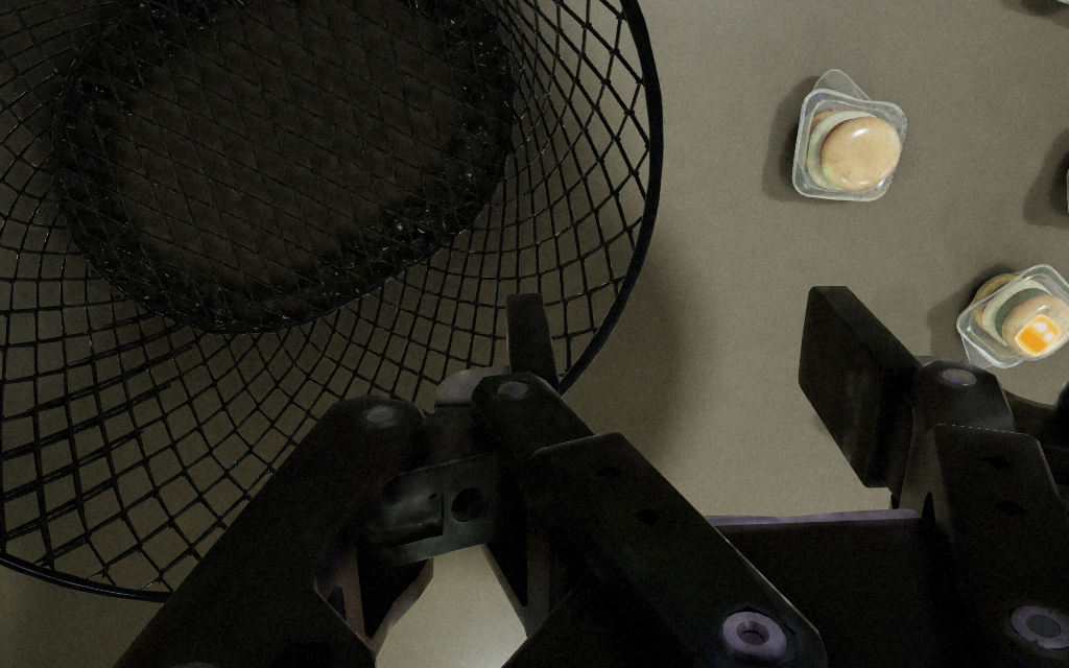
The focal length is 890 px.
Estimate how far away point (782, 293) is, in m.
0.326
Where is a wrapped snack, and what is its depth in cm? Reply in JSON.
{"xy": [1041, 310], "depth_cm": 30.5}
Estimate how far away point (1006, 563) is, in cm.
8.5
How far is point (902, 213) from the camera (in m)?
0.317
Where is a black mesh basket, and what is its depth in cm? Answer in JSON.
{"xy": [651, 92], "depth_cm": 18.2}
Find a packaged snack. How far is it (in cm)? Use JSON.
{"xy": [860, 162], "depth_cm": 27.7}
